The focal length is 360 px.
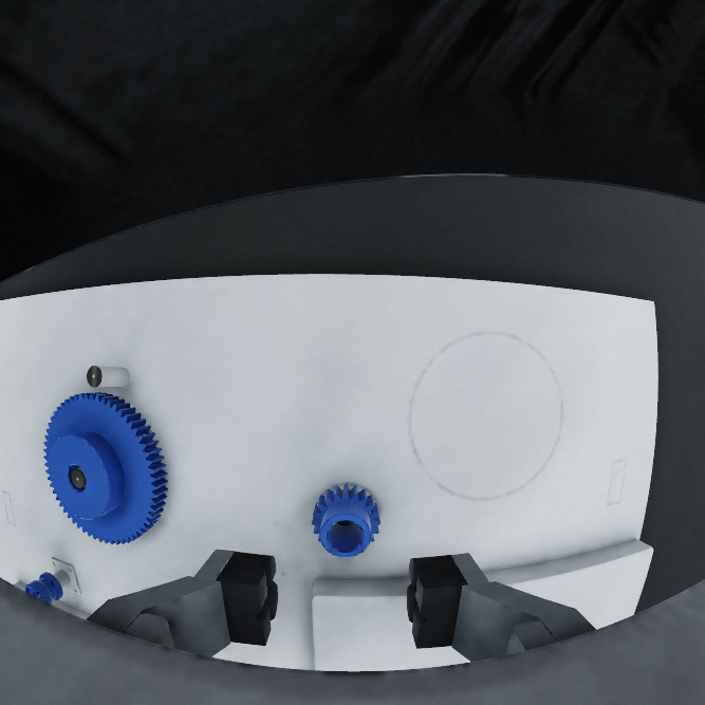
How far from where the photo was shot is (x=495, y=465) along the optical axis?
0.392 ft

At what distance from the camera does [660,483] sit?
126mm

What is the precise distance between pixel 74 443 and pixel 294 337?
92 mm

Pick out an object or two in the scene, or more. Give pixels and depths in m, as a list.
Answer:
- big blue gear (99, 451): 0.102 m
- small blue gear (344, 505): 0.105 m

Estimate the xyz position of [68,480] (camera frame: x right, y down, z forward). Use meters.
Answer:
(-0.107, 0.047, 0.099)

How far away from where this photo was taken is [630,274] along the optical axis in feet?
0.44

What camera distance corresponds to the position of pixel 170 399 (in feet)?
0.40

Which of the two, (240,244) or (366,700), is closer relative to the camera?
(366,700)

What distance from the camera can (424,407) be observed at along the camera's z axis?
121 mm

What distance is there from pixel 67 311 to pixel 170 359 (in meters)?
0.06

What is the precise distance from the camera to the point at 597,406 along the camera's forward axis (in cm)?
12.1

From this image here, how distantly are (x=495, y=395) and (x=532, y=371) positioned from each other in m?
0.02

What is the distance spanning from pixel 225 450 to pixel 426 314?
86mm

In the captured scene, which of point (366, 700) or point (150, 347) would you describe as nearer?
point (366, 700)

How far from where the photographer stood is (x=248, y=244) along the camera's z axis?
0.439 feet

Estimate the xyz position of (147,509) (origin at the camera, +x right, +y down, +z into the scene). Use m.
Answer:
(-0.076, 0.057, 0.109)

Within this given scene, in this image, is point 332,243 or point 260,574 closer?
point 260,574

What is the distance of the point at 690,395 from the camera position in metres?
0.13
